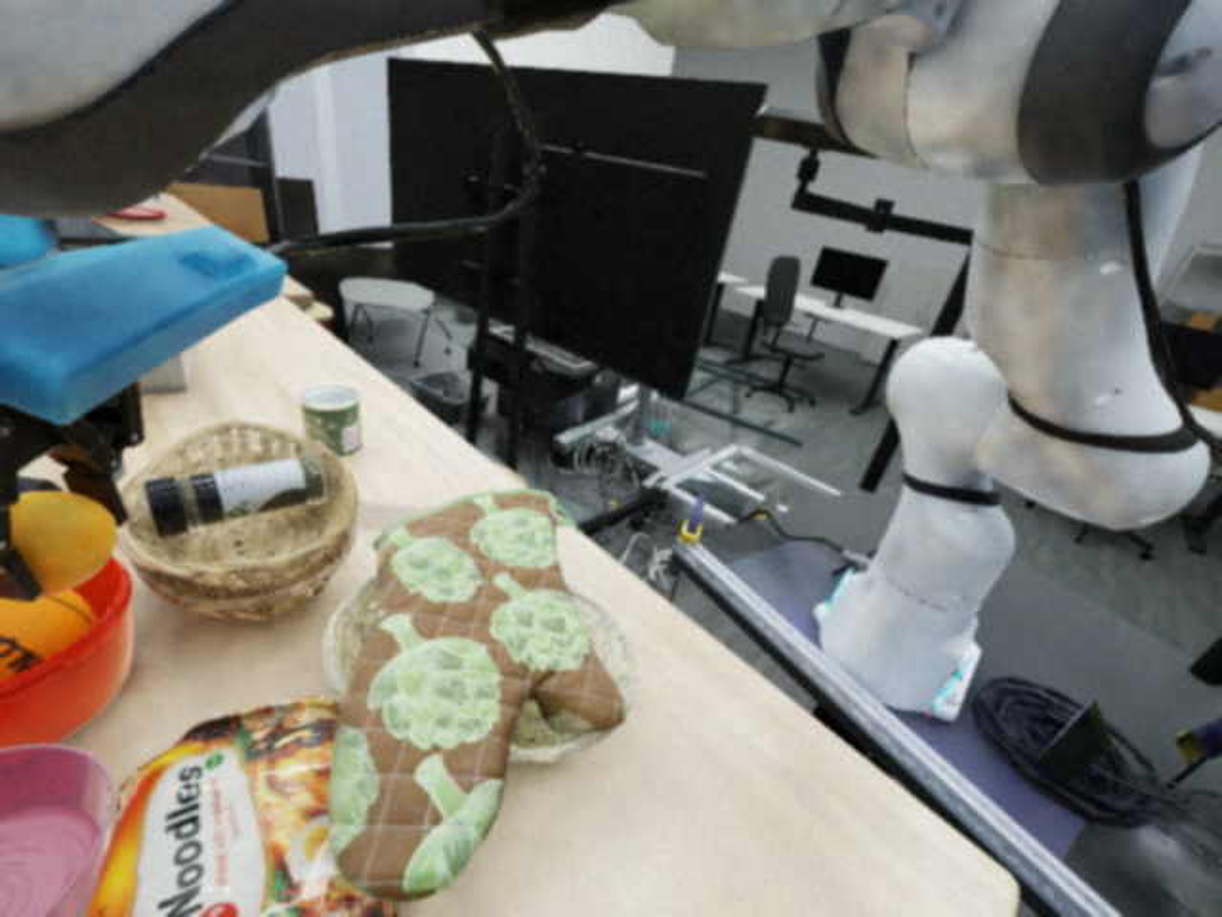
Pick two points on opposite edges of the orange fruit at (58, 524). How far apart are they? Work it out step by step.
True size ~ 5.4 cm
Edge pixels: (40, 491), (88, 578)
Size in pixels = sqrt((88 - 40)**2 + (578 - 491)**2) = 99 px
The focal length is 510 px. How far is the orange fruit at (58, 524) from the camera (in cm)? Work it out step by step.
Depth = focal length * true size / size in pixels = 510 * 5.4 / 99 = 27.8 cm
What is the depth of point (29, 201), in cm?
11.7
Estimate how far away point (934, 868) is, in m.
0.35
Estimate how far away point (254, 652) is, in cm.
40.4
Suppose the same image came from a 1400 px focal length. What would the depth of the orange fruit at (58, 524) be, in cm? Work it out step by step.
Depth = focal length * true size / size in pixels = 1400 * 5.4 / 99 = 76.4 cm
